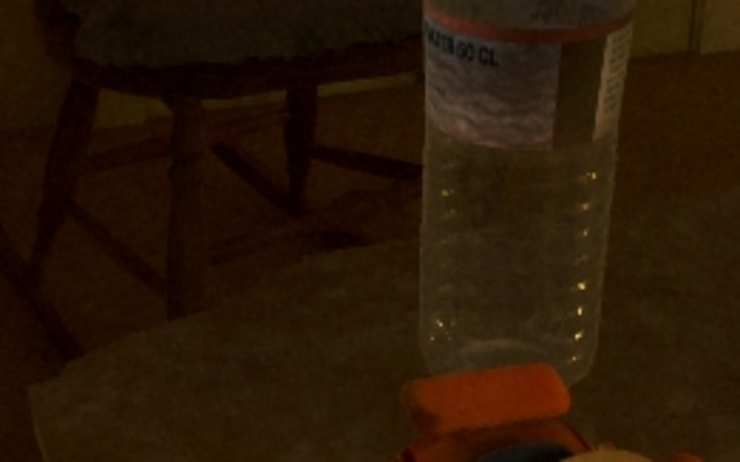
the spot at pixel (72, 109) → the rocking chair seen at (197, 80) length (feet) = 1
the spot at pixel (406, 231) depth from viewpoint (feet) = 6
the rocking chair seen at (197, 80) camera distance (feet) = 4
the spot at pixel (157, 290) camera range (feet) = 5
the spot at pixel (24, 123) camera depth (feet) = 7
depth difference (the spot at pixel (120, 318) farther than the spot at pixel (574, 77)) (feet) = 4
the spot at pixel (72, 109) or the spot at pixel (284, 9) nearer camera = spot at pixel (284, 9)
